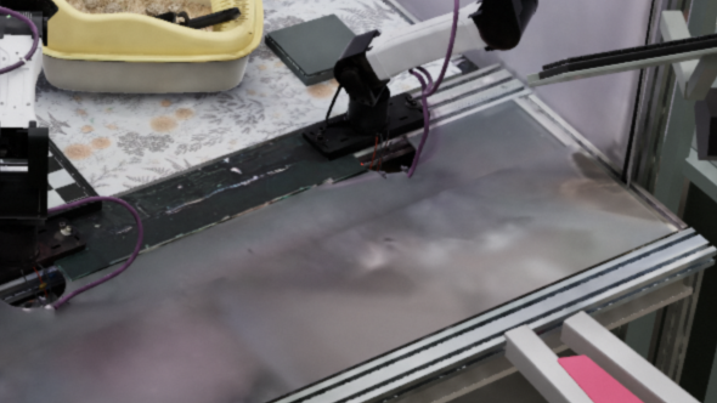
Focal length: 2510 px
Question: In this image, is the grey square plate located at column 320, row 57 over 5 feet away from the camera? True or false?
Answer: True.

Question: Report the depth value at the black slotted litter scoop located at column 205, row 21. (in feet) Digits only.
Answer: 12.7

Question: What's the camera depth reading for the spot at column 523, row 17 (feet)? Digits only.
Answer: 11.8

Question: Depth reading at the spot at column 205, row 310 (feet)? Digits only.
Answer: 11.5

Question: Please verify whether the lens is less than 20 feet from the spot at column 537, row 204. True or false?
Answer: True.

Question: How far away does the spot at column 555, row 208 sit from the point where this was shot (feet)? Digits only.
Answer: 12.3

